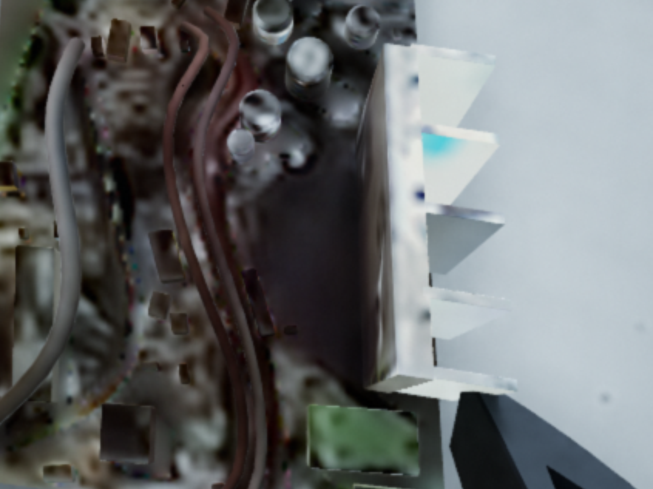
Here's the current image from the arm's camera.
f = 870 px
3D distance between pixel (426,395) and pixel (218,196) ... 48 millimeters.
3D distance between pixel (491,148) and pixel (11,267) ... 79 millimeters.
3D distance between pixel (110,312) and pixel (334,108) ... 52 millimeters.
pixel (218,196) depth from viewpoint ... 148 millimeters.
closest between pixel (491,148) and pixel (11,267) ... Pixel (491,148).
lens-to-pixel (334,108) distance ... 154 millimeters.
